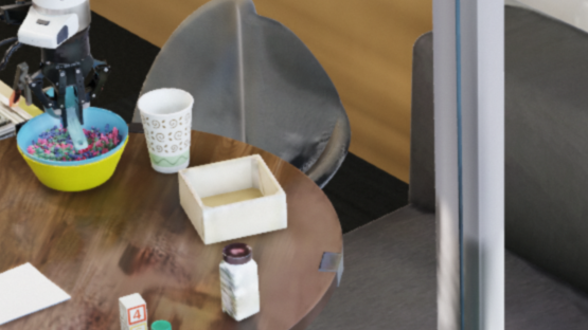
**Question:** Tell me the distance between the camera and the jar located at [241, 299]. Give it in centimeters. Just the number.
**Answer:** 420

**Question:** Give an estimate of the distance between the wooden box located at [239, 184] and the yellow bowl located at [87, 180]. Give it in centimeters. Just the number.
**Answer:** 24

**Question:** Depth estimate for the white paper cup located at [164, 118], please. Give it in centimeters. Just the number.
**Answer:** 452

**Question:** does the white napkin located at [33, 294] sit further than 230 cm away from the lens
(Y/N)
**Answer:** Y.

